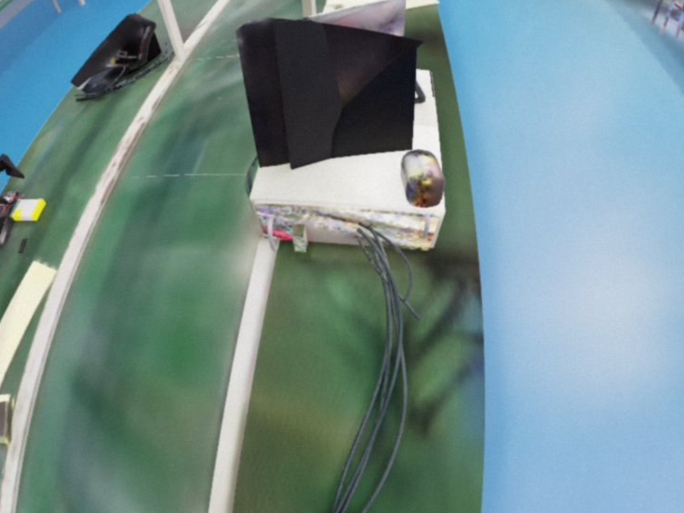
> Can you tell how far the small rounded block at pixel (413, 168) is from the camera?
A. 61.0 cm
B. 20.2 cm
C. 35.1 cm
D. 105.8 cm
A. 61.0 cm
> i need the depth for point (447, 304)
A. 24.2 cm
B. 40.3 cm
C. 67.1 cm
C. 67.1 cm
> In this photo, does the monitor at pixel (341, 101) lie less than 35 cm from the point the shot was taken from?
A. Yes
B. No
B. No
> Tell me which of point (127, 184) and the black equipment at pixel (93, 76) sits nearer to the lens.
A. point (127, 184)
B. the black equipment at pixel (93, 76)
A. point (127, 184)
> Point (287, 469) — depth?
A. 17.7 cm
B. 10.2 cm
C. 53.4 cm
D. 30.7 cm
C. 53.4 cm
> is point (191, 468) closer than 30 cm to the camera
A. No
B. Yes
A. No
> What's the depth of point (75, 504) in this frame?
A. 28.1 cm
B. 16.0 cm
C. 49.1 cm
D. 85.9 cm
C. 49.1 cm
